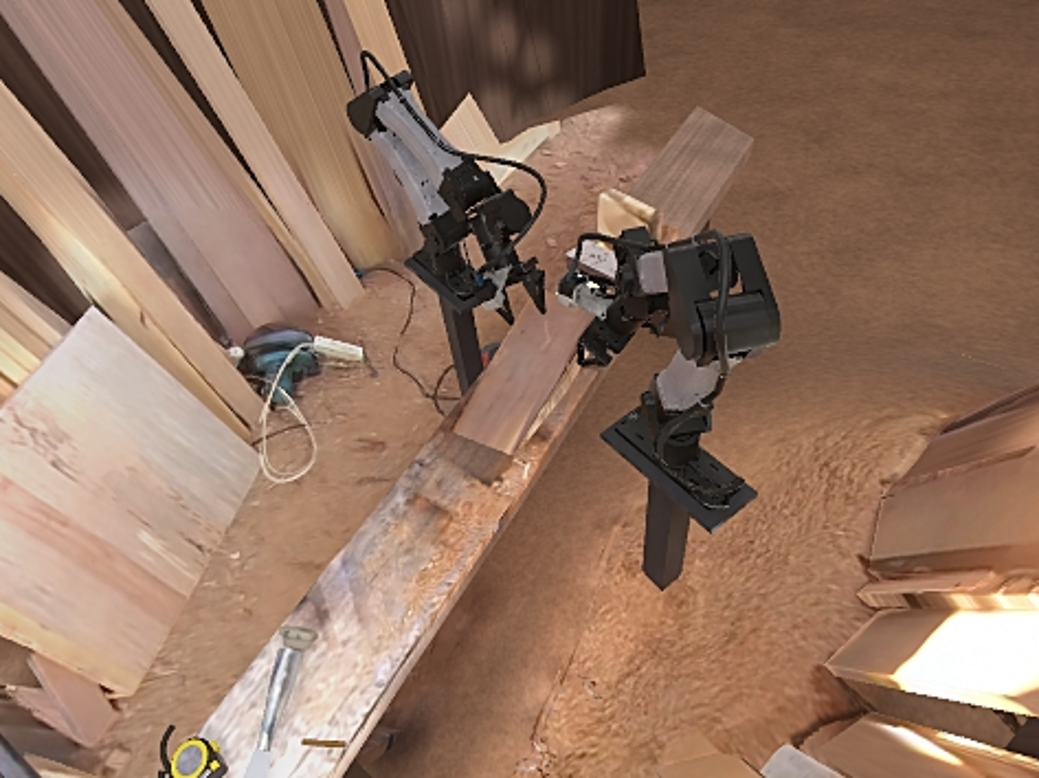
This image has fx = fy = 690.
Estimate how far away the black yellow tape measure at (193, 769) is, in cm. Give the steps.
Actual size ≈ 8.0 cm
Edges: (162, 766), (228, 773)
Size in the image = √((228 − 162)² + (773 − 766)²) = 66 px
Distance = focal length × actual size / size in the image = 690 × 8.0 / 66 = 83.6 cm
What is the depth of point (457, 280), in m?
1.406
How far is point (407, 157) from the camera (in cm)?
128.5
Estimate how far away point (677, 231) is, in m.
1.393
